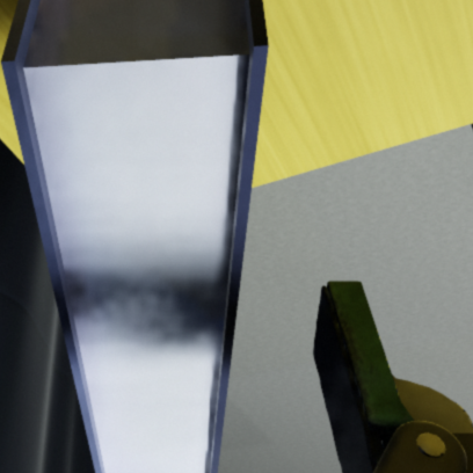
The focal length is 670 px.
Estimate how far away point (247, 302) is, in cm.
200.7
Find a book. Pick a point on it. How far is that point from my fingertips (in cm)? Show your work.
Where the fingertips would meet: pixel (150, 288), depth ≈ 16.3 cm
Book: pixel (122, 119), depth ≈ 10.2 cm
Forward = object depth - fingertip depth = 10.2 - 16.3 = -6.1 cm
Right of the fingertips ≈ -0.3 cm
Down from the fingertips ≈ -3.7 cm
Distance = sqrt(forward^2 + right^2 + down^2) = sqrt((-6.1)^2 + (-0.3)^2 + (-3.7)^2) = 7.1 cm
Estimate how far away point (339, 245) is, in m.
1.790
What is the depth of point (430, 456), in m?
0.108
